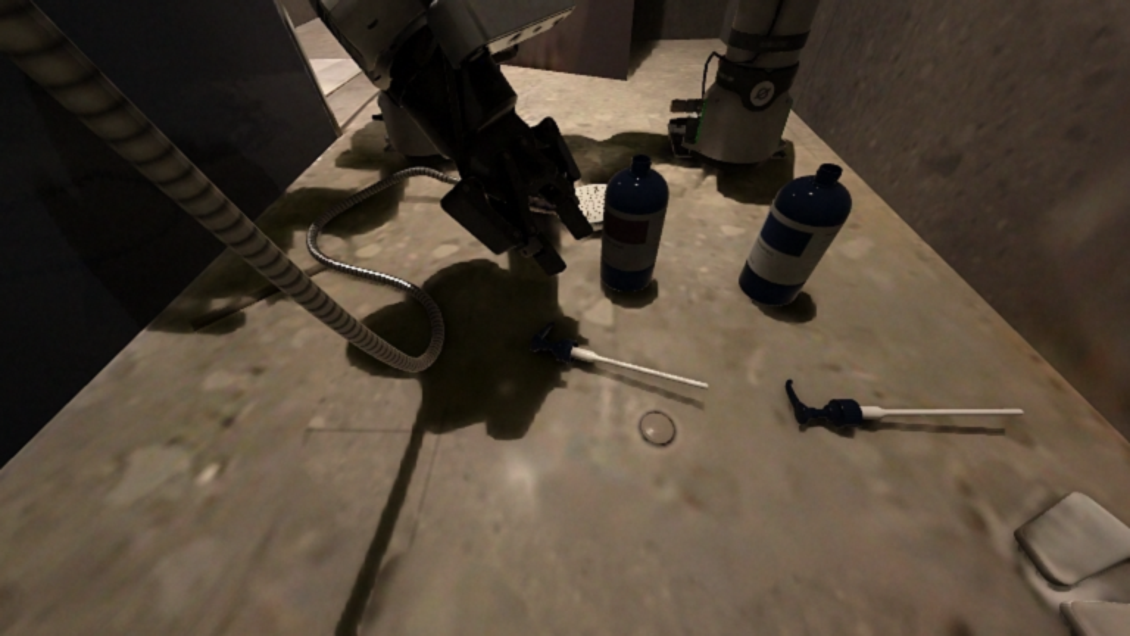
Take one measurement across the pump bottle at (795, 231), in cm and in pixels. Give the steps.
Real size ≈ 7.2 cm
Opposite edges: (766, 213), (825, 251)
Size in the image = sqrt((825 - 766)^2 + (251 - 213)^2) = 70 px
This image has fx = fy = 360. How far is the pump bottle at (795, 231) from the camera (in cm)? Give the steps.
Distance = focal length * real size / size in the image = 360 * 7.2 / 70 = 37.0 cm
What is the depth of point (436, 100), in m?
0.244
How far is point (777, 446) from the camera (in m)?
0.339
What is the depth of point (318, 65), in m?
1.197
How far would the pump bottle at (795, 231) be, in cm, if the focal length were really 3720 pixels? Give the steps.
Distance = focal length * real size / size in the image = 3720 * 7.2 / 70 = 382.6 cm
